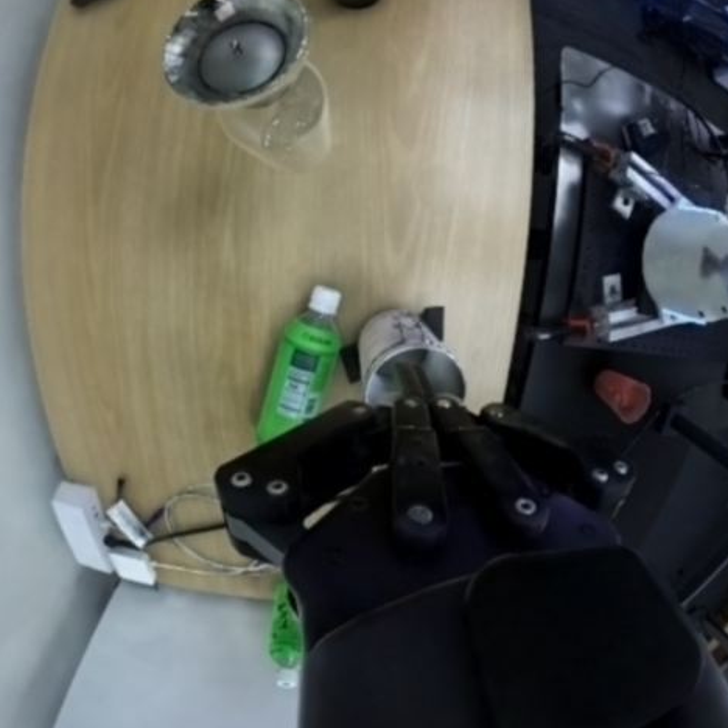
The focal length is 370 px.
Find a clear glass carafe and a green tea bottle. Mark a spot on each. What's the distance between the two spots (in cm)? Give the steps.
Clear glass carafe: pixel (301, 115), depth ≈ 22.3 cm
Green tea bottle: pixel (297, 402), depth ≈ 40.4 cm
Gap across the image ≈ 22.2 cm
Depth gap = 40.4 - 22.3 = 18.1 cm
Distance = √(gap across the image² + depth gap²) = √(22.2² + 18.1²) = 28.6 cm
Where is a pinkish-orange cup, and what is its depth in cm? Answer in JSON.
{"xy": [618, 388], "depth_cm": 44.8}
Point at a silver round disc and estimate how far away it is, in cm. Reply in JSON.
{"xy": [249, 67], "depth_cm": 15.5}
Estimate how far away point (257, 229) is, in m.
0.403
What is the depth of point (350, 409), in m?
0.121
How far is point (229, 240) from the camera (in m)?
0.404
